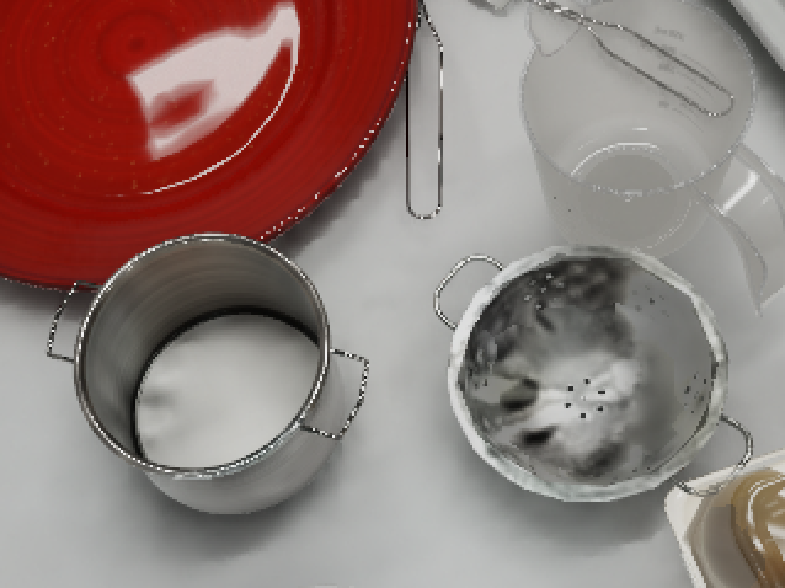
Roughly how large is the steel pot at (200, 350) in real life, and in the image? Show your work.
True size ≈ 11.1 cm
Edge pixels: (132, 258), (299, 491)
Size in the image = √((299 - 132)² + (491 - 258)²) = 287 px
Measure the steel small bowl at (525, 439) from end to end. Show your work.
True size ≈ 10.0 cm
Edge pixels: (450, 390), (727, 357)
Size in the image = √((727 - 450)² + (390 - 357)²) = 279 px
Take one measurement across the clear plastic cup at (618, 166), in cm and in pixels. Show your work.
True size ≈ 8.2 cm
Edge pixels: (543, 194), (752, 119)
Size in the image = √((752 - 543)² + (194 - 119)²) = 222 px
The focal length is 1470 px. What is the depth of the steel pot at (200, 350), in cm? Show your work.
Depth = focal length × true size / size in the image = 1470 × 11.1 / 287 = 56.9 cm
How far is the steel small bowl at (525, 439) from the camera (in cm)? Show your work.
Depth = focal length × true size / size in the image = 1470 × 10.0 / 279 = 52.7 cm
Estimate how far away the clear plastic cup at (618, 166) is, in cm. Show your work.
Depth = focal length × true size / size in the image = 1470 × 8.2 / 222 = 54.3 cm
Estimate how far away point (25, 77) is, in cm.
67.0
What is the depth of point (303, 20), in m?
0.656
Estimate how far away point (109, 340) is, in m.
0.572
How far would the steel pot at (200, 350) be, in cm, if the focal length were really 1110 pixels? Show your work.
Depth = focal length × true size / size in the image = 1110 × 11.1 / 287 = 42.9 cm
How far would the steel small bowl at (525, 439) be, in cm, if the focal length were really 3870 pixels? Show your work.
Depth = focal length × true size / size in the image = 3870 × 10.0 / 279 = 138.7 cm
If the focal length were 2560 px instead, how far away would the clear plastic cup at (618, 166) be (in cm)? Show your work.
Depth = focal length × true size / size in the image = 2560 × 8.2 / 222 = 94.6 cm
